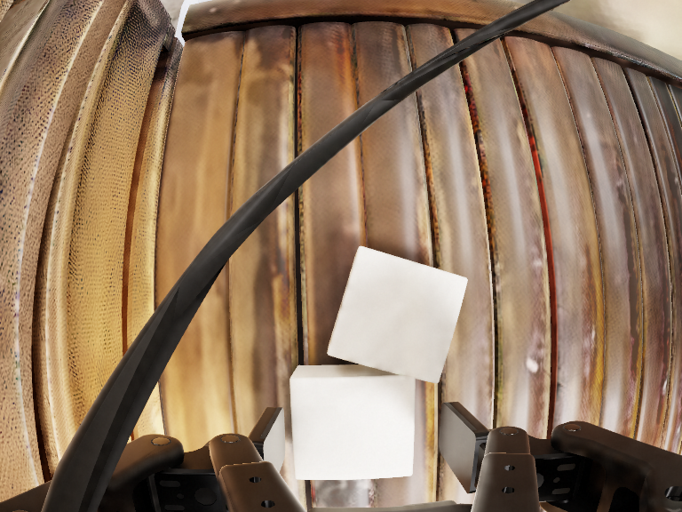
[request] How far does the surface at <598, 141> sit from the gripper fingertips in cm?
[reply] 21.3cm
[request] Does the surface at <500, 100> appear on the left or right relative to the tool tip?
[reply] right
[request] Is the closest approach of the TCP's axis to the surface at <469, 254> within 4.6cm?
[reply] no
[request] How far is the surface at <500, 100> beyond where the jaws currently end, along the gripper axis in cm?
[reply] 2.4cm
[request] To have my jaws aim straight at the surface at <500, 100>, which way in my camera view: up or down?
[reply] up
